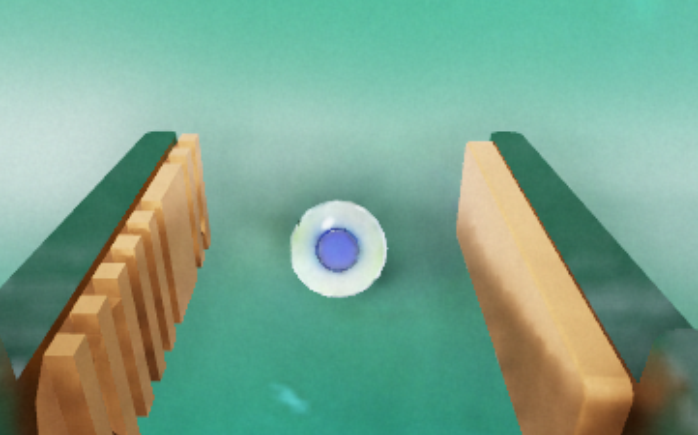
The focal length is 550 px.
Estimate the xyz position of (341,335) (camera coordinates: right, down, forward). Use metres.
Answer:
(-0.001, 0.018, 0.089)

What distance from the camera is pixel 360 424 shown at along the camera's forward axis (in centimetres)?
9.1

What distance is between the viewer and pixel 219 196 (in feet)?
0.28

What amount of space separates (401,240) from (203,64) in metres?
0.04

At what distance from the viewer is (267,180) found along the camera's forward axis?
0.279 ft

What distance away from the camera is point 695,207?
0.283ft

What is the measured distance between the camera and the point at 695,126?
3.32 inches

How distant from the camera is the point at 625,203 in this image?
86mm

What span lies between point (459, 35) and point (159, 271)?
55mm

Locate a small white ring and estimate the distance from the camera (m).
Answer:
(337, 265), 0.085 m

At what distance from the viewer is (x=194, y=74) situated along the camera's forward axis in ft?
0.27

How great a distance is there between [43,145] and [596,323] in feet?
0.26

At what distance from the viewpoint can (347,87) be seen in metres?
0.08

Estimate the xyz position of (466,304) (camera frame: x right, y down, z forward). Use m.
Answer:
(0.018, 0.013, 0.088)
